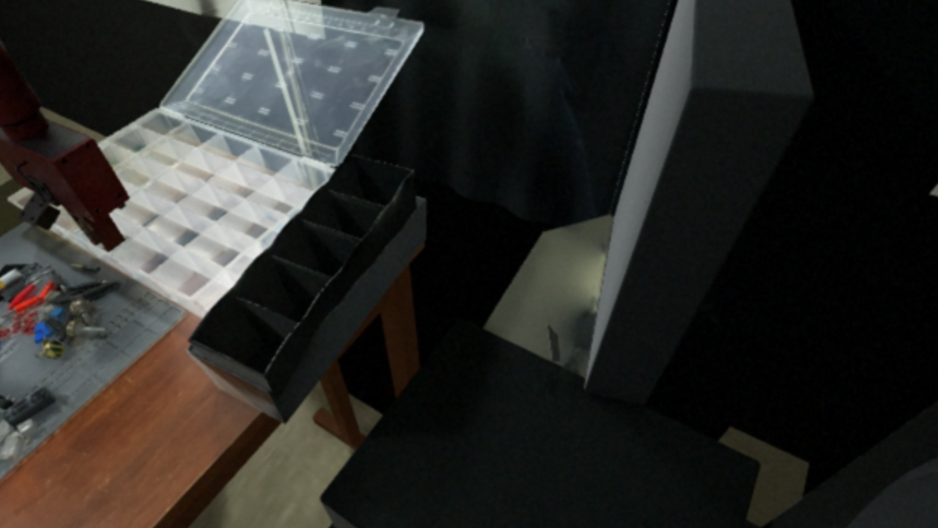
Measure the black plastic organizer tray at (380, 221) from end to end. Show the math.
Actual span: about 28.8 cm
Edge pixels: (228, 392), (399, 166)
Span in pixels = sqrt((399 - 228)^2 + (392 - 166)^2) = 283 px
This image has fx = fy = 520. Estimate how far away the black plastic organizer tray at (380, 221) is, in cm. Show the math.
Depth = focal length * actual span / span in pixels = 520 * 28.8 / 283 = 52.9 cm
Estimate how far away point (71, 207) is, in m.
0.53
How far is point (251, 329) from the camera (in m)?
0.50
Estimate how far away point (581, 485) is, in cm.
46.6
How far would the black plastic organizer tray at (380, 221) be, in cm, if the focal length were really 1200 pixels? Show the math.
Depth = focal length * actual span / span in pixels = 1200 * 28.8 / 283 = 122.1 cm
